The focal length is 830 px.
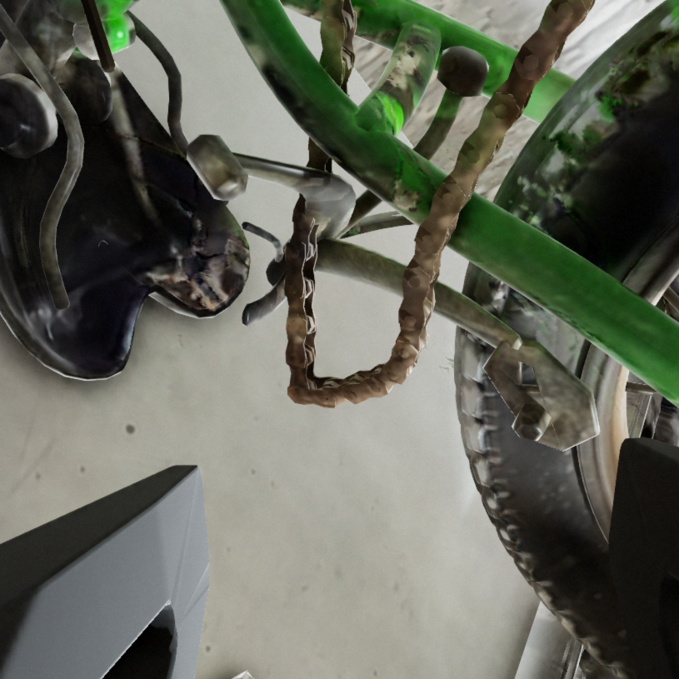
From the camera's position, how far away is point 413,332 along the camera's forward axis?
230mm

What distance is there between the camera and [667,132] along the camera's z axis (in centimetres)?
20.4

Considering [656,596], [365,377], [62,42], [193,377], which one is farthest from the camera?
[193,377]

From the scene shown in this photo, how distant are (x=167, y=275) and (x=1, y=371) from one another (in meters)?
0.089

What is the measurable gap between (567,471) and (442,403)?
0.698ft

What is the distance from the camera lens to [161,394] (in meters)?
0.359

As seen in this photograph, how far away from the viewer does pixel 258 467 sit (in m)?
0.382

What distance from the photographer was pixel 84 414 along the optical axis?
33.2 centimetres

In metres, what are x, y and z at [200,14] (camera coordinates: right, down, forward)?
(-0.077, -0.180, 0.459)

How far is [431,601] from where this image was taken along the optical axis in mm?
429

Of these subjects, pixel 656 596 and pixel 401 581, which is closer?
pixel 656 596

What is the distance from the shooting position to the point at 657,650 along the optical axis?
7.2cm

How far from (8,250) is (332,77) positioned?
0.515 feet

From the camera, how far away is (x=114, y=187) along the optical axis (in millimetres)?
371

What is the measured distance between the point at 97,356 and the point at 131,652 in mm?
269

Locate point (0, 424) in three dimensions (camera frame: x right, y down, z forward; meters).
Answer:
(-0.123, 0.031, 0.308)

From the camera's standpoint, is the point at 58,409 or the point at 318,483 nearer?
the point at 58,409

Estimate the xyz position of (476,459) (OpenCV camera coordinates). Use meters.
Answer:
(0.049, 0.042, 0.292)

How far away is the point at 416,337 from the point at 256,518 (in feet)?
0.565

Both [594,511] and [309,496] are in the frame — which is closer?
[594,511]

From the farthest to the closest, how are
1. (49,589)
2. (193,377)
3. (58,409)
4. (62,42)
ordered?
(193,377) → (58,409) → (62,42) → (49,589)

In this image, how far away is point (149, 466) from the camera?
344mm

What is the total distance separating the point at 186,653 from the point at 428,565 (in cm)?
37.4
